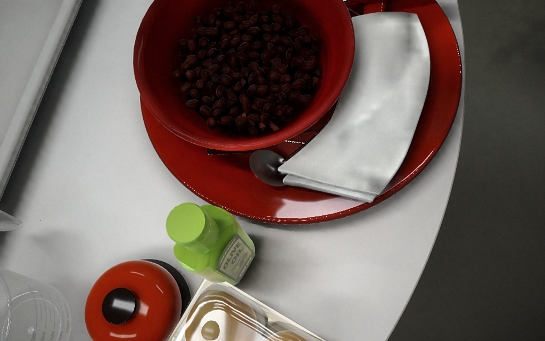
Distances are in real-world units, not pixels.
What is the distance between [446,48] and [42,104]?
0.350 m

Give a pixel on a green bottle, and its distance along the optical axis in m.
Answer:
(203, 237), 0.223 m

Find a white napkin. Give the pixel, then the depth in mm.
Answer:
(385, 134), 310 mm

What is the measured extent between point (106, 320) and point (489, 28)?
125.8 centimetres

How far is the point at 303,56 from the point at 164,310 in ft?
0.694

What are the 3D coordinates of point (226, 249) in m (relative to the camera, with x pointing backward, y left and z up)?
(-0.255, 0.026, -0.045)

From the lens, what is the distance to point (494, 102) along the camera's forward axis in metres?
1.137

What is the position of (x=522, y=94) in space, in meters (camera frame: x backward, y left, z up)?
(-1.135, -0.641, 0.194)

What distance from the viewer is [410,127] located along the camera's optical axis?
0.311 m

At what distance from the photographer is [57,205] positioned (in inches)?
14.32

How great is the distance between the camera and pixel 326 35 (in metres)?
0.345

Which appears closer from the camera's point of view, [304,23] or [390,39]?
[390,39]

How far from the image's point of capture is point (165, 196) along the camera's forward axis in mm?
356

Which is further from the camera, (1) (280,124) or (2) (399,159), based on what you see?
(1) (280,124)

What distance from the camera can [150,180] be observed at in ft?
1.188

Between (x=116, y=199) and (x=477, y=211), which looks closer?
(x=116, y=199)

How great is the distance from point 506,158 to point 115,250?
3.336ft

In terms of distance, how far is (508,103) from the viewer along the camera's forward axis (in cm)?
113.2

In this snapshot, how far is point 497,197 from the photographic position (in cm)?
105.3
